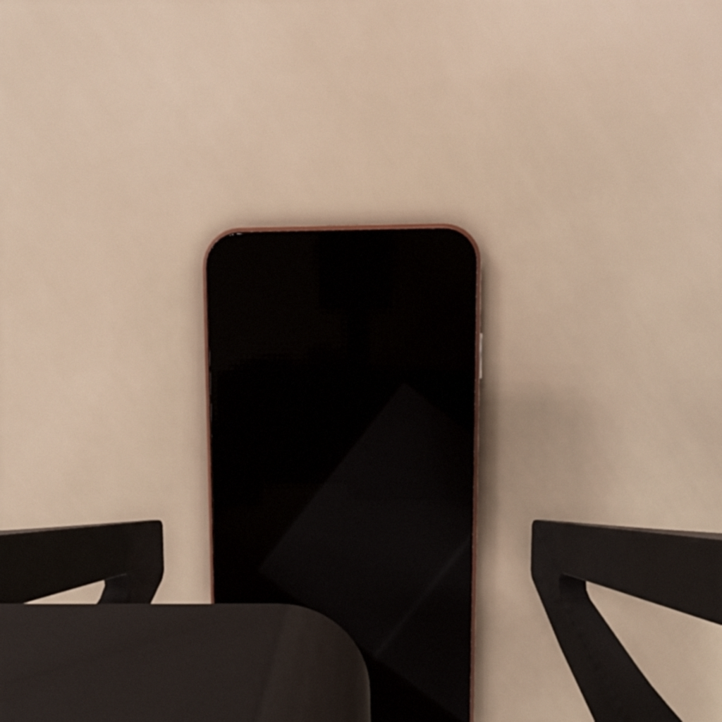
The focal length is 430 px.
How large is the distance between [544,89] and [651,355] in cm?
8.6

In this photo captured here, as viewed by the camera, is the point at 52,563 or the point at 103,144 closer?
the point at 52,563

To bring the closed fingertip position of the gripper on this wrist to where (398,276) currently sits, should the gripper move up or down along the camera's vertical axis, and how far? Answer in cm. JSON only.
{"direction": "up", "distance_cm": 6.9}

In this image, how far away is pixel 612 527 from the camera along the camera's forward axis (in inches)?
2.97

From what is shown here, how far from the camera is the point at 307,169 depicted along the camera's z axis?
0.423ft

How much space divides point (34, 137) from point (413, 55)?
115 mm

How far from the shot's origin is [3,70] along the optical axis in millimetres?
127

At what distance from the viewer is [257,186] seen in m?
0.129

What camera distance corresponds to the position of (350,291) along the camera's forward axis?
121 millimetres

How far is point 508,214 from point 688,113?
6.1 centimetres

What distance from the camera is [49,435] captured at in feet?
0.440

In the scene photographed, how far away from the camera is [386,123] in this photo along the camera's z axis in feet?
0.420

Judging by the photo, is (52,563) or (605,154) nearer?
(52,563)

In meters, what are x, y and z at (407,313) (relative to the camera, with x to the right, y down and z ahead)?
(0.013, -0.013, 0.121)

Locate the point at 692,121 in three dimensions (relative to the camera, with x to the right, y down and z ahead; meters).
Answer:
(0.099, -0.071, 0.128)

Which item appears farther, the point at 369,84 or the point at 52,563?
the point at 369,84

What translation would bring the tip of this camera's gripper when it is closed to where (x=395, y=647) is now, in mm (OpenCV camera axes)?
(13, 39, 23)

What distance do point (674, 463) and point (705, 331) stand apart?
4.2 cm

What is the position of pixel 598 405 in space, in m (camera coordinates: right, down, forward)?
(0.074, 0.014, 0.133)

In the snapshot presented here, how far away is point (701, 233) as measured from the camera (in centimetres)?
13.0

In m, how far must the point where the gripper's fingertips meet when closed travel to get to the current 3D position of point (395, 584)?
0.032

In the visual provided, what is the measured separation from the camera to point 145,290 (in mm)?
131

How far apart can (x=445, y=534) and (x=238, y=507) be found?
6.0 centimetres

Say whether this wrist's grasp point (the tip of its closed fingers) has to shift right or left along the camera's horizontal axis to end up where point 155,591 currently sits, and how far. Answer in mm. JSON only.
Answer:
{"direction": "left", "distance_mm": 44}

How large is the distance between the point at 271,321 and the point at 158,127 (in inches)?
2.69
